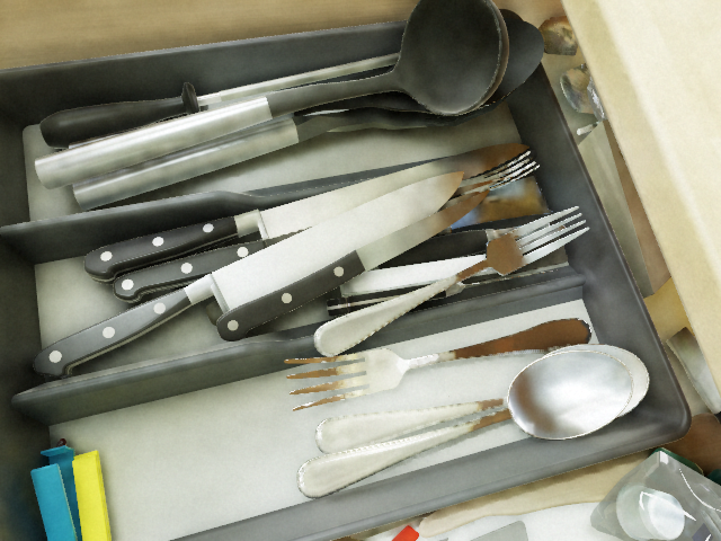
Range to the point at (135, 175)? A rough figure will do. Tell me briefly. 38cm, roughly.
Please compute the straight-line distance between the metal spoon located at (542, 388) and the dinner fork located at (344, 337). A rough figure will do. Tell me briefly. About 14cm.
What depth does the camera see the metal spoon located at (542, 388) at? A rough figure will do. Tell me briefly. Estimated at 38cm.
Judging by depth only, is the ladle located at (443, 69) nearer to the viewer than the black handled kitchen knife located at (141, 249)? Write 1 for yes and 0 for no. 0
